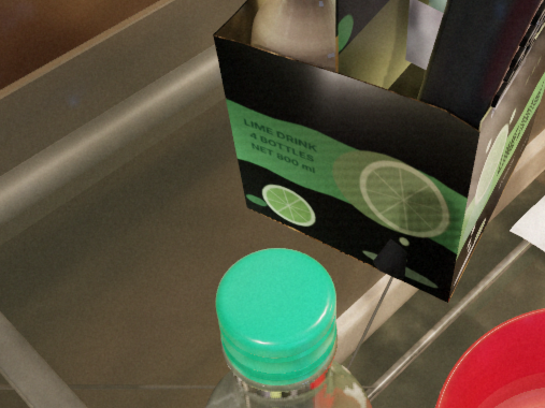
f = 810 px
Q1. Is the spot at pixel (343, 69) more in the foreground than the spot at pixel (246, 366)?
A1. no

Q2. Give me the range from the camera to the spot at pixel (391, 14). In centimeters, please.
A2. 32.2 centimeters

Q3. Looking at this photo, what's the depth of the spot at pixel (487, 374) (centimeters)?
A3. 30.1 centimeters

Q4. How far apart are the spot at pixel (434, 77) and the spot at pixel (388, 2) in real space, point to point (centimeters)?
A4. 5.0 centimeters

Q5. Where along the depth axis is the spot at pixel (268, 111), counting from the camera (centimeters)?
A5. 32.8 centimeters

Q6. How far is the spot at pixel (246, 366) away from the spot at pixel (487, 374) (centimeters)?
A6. 15.7 centimeters

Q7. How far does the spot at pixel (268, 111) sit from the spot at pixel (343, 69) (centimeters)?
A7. 4.0 centimeters

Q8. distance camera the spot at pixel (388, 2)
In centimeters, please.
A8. 31.4 centimeters

